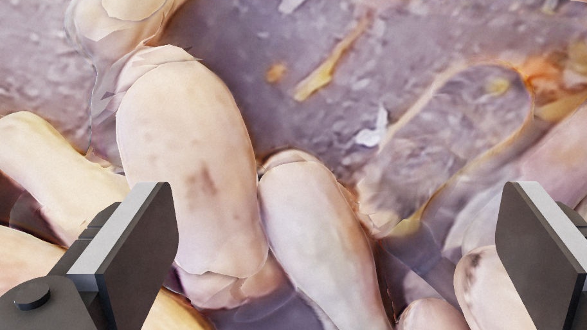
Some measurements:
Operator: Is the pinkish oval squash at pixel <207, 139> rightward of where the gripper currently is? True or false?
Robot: false
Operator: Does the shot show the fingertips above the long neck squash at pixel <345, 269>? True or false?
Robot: true
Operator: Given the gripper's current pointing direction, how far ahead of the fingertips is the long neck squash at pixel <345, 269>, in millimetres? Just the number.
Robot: 334
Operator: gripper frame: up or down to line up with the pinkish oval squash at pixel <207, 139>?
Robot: down
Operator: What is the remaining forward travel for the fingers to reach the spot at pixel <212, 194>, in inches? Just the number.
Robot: 13.7
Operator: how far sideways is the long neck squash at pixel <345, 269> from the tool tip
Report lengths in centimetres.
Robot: right: 1.8
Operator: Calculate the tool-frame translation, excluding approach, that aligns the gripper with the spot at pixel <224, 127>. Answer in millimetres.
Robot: left: 125; down: 140
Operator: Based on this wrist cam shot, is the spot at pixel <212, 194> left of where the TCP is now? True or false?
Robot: true
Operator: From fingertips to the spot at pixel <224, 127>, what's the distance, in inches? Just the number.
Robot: 17.1
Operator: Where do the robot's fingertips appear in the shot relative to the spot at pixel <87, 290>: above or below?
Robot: above
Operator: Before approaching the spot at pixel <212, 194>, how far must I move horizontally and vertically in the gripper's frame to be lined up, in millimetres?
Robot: left: 136; down: 205
